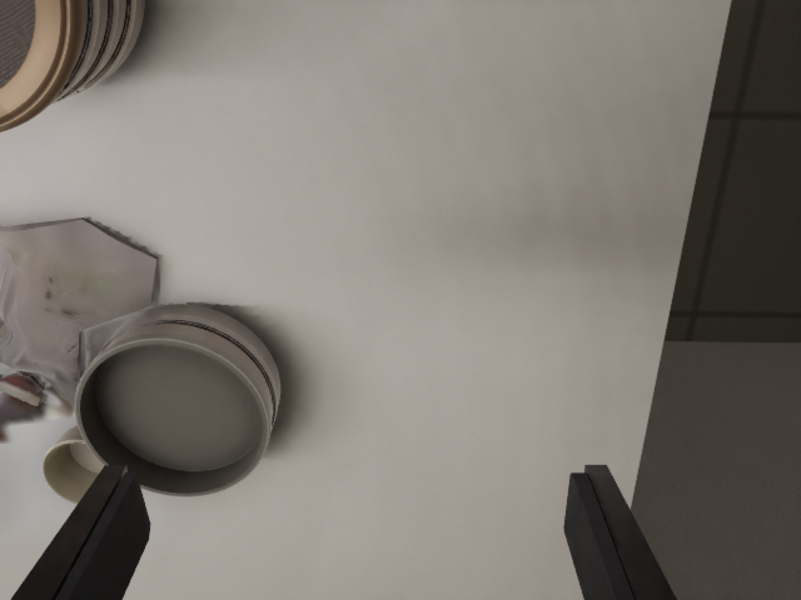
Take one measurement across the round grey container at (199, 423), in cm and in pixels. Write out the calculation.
True size ≈ 6.8 cm
Endpoints: (94, 358), (260, 461)
Size in the image = √((260 − 94)² + (461 − 358)²) = 195 px
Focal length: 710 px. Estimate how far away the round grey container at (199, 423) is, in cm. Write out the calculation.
Depth = focal length × true size / size in the image = 710 × 6.8 / 195 = 24.8 cm
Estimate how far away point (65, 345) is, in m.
0.264
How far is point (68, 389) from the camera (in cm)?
27.6
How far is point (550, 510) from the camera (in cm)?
30.4
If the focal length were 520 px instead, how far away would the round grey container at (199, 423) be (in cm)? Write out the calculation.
Depth = focal length × true size / size in the image = 520 × 6.8 / 195 = 18.1 cm
